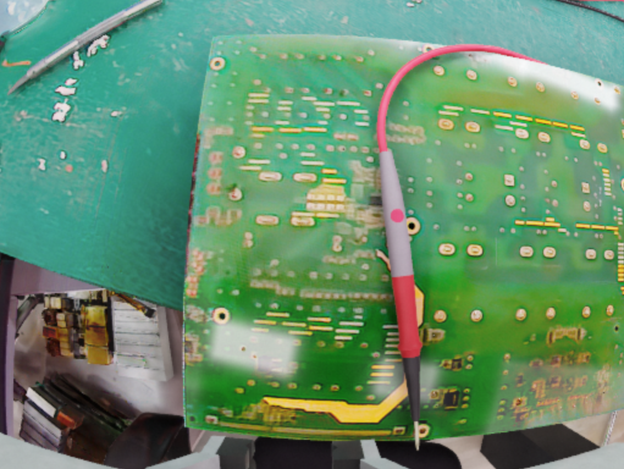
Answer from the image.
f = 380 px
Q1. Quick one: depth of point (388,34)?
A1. Approximately 216 millimetres.

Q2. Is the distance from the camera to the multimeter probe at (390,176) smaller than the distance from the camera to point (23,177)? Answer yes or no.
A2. yes

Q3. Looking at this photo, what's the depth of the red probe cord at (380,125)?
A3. It's roughly 165 millimetres from the lens.

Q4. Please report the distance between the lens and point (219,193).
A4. Approximately 170 millimetres.

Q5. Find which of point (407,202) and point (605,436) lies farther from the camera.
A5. Point (605,436).

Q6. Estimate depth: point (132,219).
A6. It's roughly 209 millimetres from the lens.

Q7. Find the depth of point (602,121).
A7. Close to 169 millimetres.

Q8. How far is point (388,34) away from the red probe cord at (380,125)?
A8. Just about 94 millimetres.

